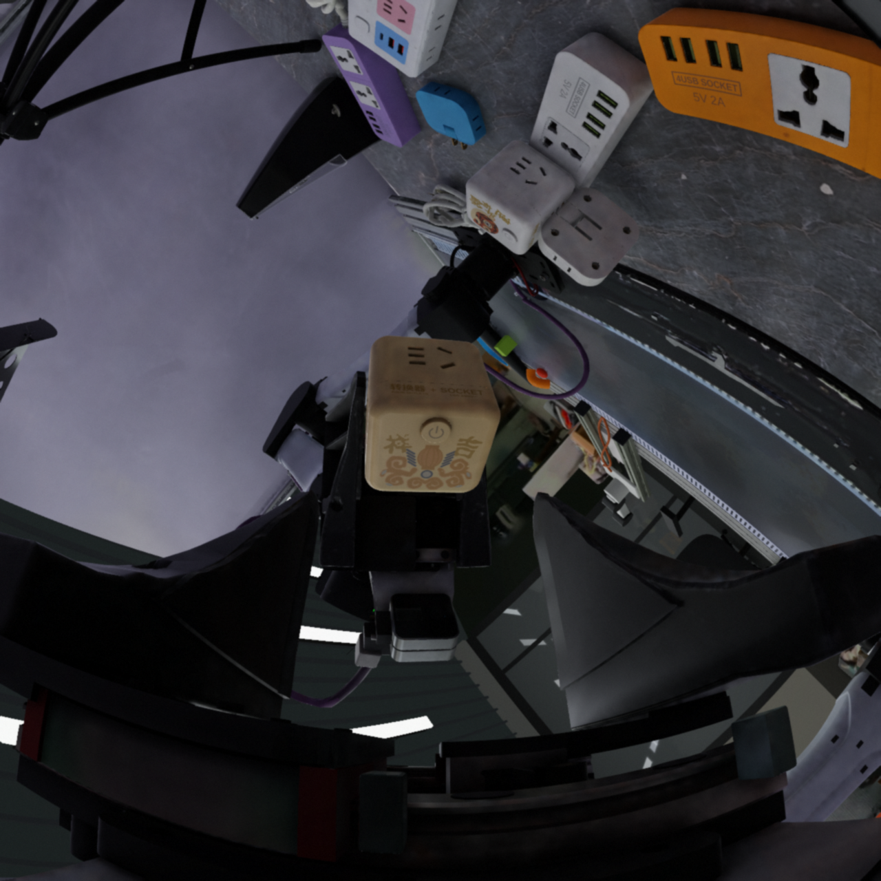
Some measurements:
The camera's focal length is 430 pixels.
To grasp the white power strip near column 592, row 93, the jaws have to slide right.
To grasp the orange power strip near column 702, row 76, the jaws have to slide right.
To grasp the black music stand near column 188, row 65, the jaws have to slide left.
To grasp the white flat square plug near column 582, row 257, the jaws have to slide right.
To grasp the blue square plug adapter near column 457, row 106, the jaws have to slide right.
To grasp pixel column 390, row 601, the jaws have to slide left.
